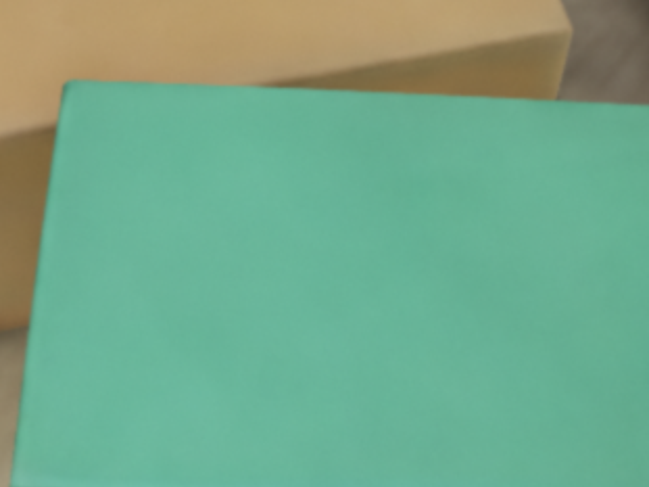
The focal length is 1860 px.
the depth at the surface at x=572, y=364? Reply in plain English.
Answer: 133 mm.
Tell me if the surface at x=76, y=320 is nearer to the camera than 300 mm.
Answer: Yes
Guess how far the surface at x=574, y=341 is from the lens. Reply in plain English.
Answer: 134 mm, roughly.
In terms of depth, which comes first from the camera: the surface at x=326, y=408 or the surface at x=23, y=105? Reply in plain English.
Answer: The surface at x=326, y=408.
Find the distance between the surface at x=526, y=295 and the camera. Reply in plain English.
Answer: About 136 mm.
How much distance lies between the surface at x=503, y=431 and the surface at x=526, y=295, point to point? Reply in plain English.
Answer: My estimate is 11 mm.
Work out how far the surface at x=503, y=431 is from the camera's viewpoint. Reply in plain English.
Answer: About 130 mm.
